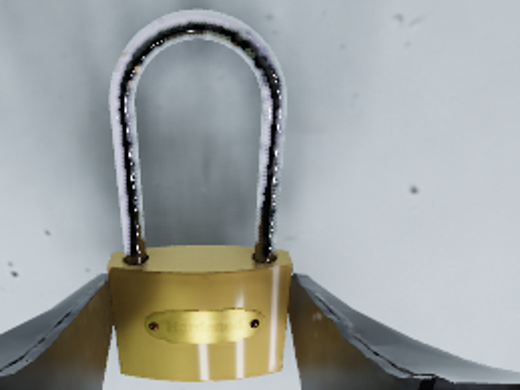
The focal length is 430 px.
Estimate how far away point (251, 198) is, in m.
0.156
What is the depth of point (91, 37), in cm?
13.2
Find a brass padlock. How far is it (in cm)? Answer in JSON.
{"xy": [235, 338], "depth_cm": 14.1}
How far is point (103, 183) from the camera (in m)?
0.155
